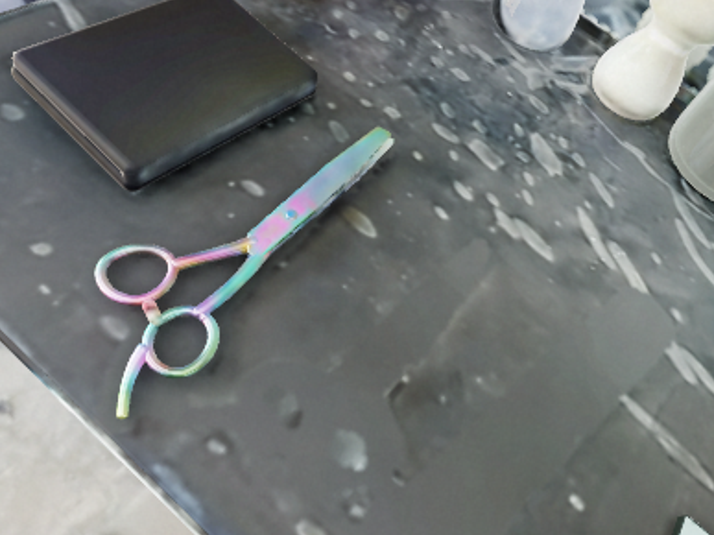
If you measured from the camera, would the point at [663, 174] or the point at [233, 48] be closer?
The point at [233, 48]
Which is at a greater distance from the camera, the black rectangular case at [161, 72] or the point at [674, 74]?
The point at [674, 74]
How far from the camera would you say the rainbow scissors at [301, 214] is?
About 0.249 metres
